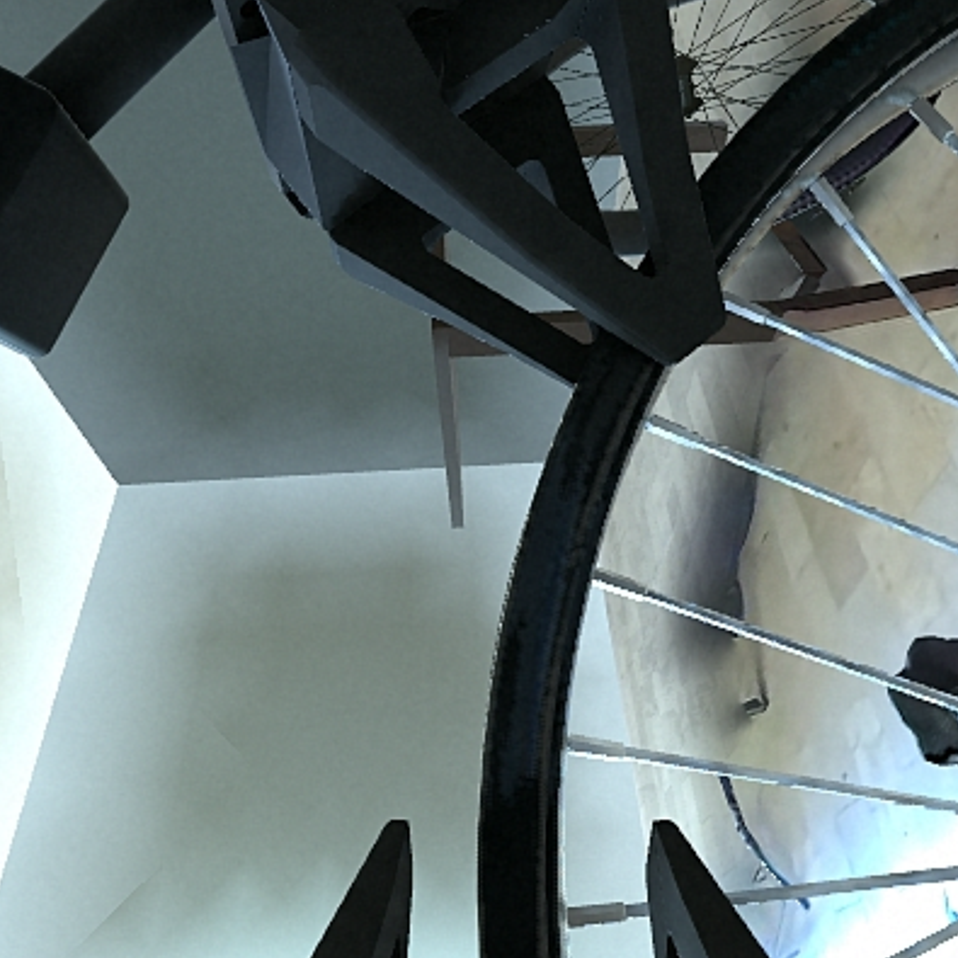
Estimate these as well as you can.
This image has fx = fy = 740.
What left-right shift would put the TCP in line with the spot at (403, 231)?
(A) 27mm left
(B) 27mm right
(A) 27mm left

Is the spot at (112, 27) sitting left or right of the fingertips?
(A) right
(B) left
(B) left

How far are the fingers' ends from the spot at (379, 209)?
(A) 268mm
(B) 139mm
(B) 139mm

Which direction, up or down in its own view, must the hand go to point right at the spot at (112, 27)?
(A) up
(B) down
(A) up

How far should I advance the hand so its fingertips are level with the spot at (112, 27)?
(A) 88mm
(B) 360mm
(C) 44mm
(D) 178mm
(A) 88mm

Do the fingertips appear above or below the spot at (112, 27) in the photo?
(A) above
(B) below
(B) below

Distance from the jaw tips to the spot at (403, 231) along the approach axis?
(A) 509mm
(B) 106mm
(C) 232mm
(B) 106mm

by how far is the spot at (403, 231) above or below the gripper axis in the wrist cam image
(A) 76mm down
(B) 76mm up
(B) 76mm up

